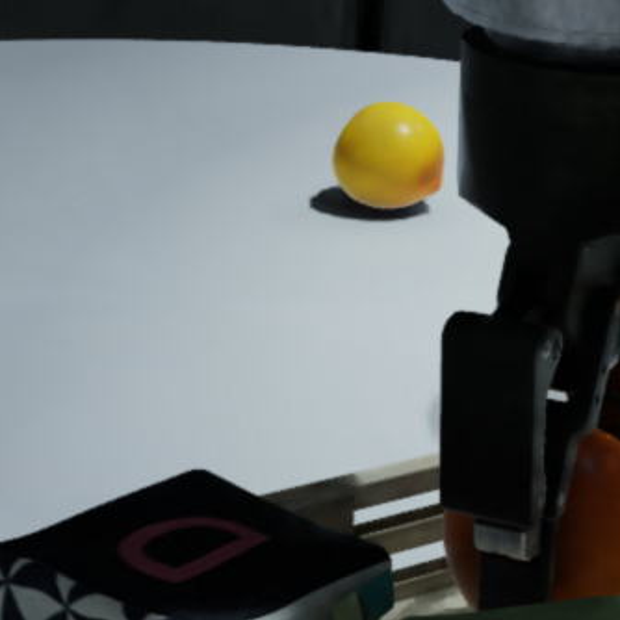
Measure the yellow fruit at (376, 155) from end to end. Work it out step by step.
Physical span ≈ 6.0 cm
Edge pixels: (332, 155), (445, 155)
Span in the image = 445 − 332 = 113 px
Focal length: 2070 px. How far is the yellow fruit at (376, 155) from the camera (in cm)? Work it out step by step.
Depth = focal length × physical span ÷ span in the image = 2070 × 6.0 ÷ 113 = 109.9 cm
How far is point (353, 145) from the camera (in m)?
1.088
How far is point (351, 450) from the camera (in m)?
0.824
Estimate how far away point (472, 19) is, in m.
0.555
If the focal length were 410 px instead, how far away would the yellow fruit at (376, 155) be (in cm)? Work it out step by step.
Depth = focal length × physical span ÷ span in the image = 410 × 6.0 ÷ 113 = 21.8 cm
